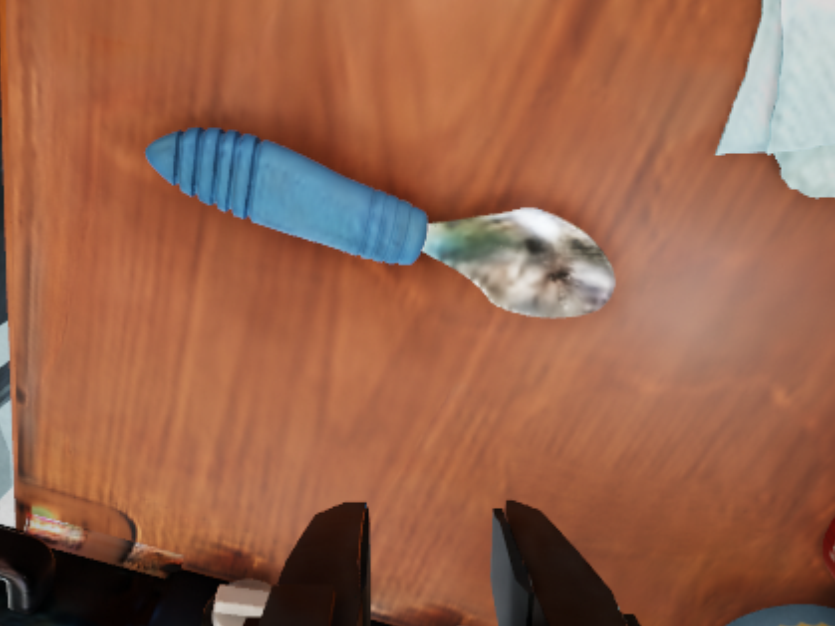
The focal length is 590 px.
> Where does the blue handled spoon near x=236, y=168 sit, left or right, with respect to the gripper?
Easy: left.
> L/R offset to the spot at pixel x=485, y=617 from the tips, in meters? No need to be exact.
0.03 m right.
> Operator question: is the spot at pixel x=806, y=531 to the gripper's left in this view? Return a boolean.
False
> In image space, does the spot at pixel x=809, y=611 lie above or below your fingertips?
In the image, the spot at pixel x=809, y=611 is below the fingertips.
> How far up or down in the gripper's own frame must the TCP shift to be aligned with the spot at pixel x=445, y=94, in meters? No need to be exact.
Move 0.11 m up.
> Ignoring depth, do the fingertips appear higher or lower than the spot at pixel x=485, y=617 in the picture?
The fingertips are higher in the picture.
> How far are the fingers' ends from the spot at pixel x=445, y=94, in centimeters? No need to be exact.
12 cm in a straight line.
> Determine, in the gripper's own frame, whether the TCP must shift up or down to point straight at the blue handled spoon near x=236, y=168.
The gripper should go up.
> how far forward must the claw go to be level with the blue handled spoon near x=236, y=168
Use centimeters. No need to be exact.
4 cm from the fingertips.
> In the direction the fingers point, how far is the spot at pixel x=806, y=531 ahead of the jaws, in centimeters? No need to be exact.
About 6 cm.
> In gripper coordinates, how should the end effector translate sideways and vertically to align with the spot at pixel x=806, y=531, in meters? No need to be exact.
It's 0.14 m right and 0.04 m down.
